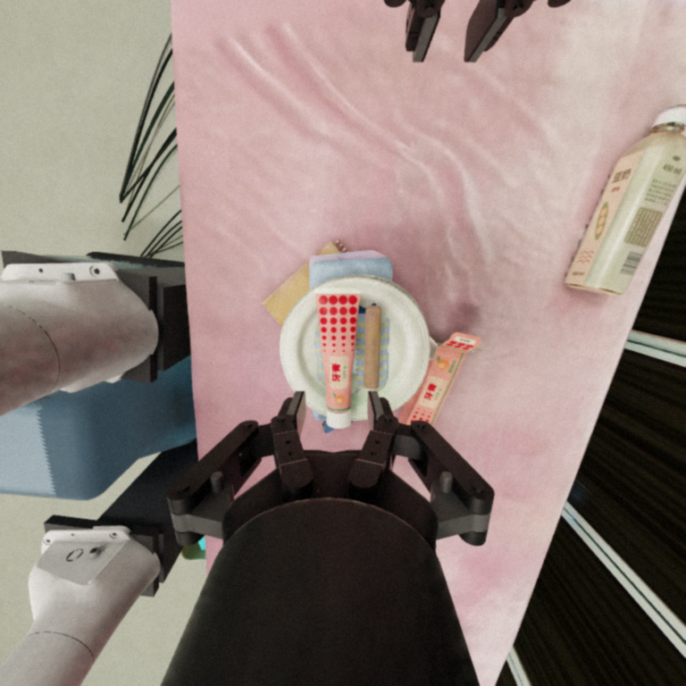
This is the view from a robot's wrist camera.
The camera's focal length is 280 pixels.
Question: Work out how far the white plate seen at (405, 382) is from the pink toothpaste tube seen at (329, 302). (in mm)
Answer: About 137 mm.

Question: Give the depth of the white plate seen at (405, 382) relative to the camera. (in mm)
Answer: About 343 mm.

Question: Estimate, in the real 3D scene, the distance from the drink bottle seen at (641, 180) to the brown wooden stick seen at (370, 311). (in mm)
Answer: About 369 mm.

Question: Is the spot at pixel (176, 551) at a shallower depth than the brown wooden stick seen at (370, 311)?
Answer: No.

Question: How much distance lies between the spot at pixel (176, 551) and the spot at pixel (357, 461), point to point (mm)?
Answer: About 776 mm.

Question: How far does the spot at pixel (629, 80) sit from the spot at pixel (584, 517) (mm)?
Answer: About 1076 mm.

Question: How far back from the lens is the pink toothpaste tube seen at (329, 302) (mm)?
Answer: About 308 mm.

